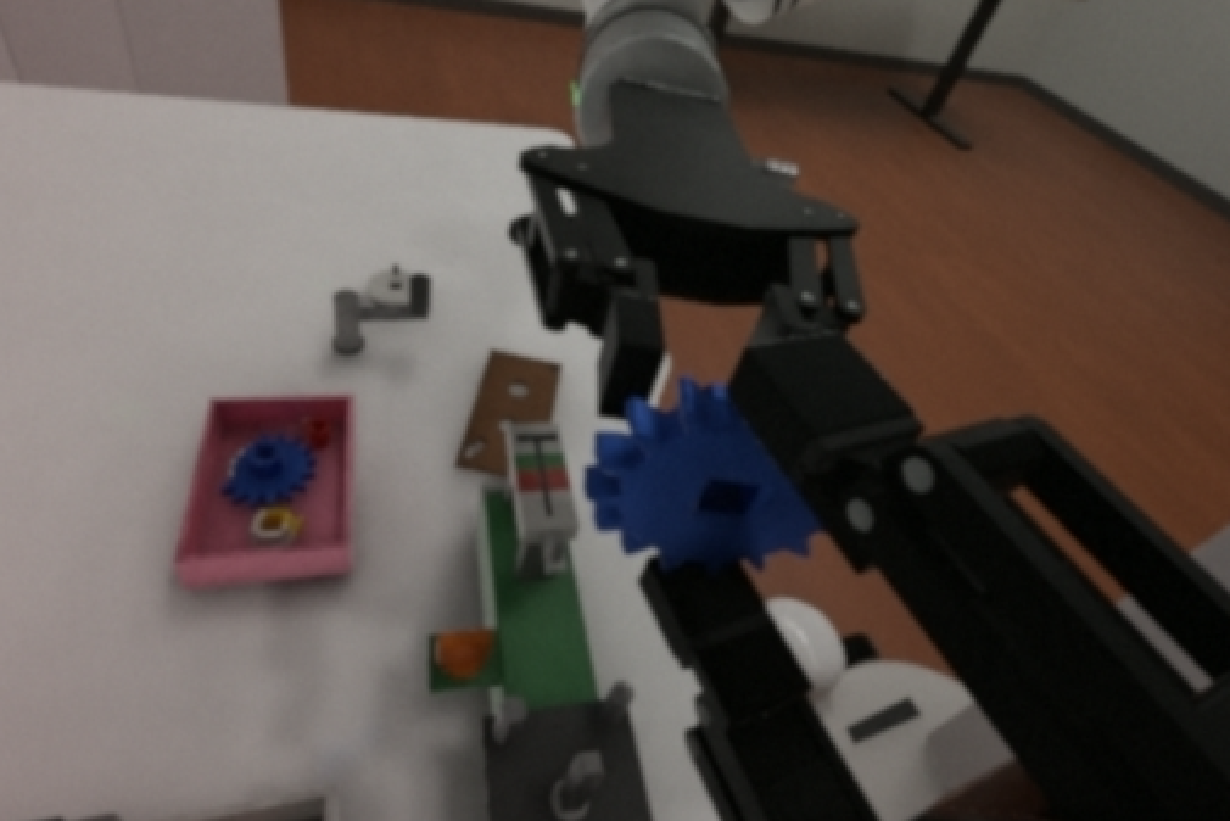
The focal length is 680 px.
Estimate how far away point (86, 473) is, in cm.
35.1
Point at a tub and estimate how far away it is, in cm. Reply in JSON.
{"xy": [217, 537], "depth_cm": 33.6}
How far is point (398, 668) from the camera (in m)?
0.31
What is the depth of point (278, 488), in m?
0.35
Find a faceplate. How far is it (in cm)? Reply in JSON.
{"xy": [532, 408], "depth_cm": 44.2}
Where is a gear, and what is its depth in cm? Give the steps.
Location: (264, 461)
Endpoints: (246, 446), (291, 501)
Apparent size = √((291 − 246)² + (501 − 446)²) = 71 px
Real size ≈ 3.7 cm
Depth = focal length × real size ÷ apparent size = 680 × 3.7 ÷ 71 = 35.4 cm
